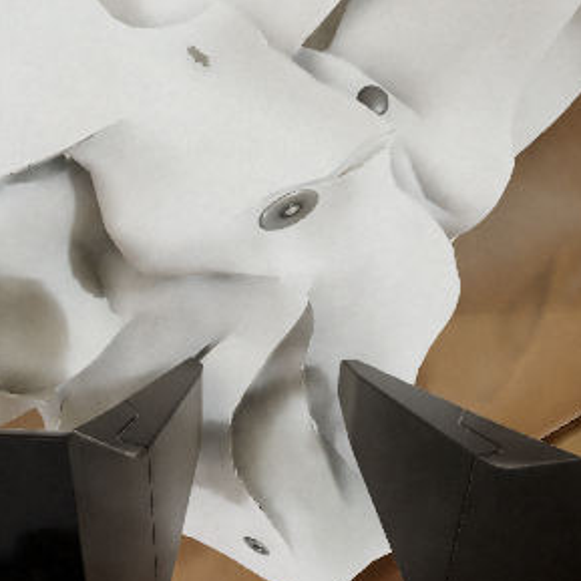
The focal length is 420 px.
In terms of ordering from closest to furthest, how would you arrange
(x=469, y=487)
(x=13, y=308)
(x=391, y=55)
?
(x=469, y=487) → (x=13, y=308) → (x=391, y=55)

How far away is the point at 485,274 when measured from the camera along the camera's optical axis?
20.8 centimetres

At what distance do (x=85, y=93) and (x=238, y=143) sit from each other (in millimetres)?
32

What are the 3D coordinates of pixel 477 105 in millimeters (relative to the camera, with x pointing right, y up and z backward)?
(48, 50, -129)

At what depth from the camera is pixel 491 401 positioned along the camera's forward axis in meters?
0.21

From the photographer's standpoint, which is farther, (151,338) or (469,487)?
(151,338)

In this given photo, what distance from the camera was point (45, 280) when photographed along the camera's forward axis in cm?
9.1

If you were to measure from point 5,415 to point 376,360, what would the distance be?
98 mm

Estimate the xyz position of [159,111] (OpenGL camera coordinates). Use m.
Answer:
(-0.027, 0.035, -0.079)

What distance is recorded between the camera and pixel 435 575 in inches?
2.77

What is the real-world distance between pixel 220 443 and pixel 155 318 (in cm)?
3.4

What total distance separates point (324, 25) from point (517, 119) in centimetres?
8.6

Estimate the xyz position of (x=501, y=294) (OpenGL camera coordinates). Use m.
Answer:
(0.089, -0.003, -0.211)

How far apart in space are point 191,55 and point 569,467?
0.402 feet

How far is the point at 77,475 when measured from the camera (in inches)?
1.35

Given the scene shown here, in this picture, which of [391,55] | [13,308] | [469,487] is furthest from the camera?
[391,55]

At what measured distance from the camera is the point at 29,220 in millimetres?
80

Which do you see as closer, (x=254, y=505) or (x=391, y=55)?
(x=254, y=505)

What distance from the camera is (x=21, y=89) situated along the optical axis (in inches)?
2.64

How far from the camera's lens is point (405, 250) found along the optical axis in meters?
0.12

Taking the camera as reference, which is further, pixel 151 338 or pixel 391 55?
pixel 391 55

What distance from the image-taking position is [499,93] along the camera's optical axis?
5.08 inches

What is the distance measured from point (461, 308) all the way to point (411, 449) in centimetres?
14.0
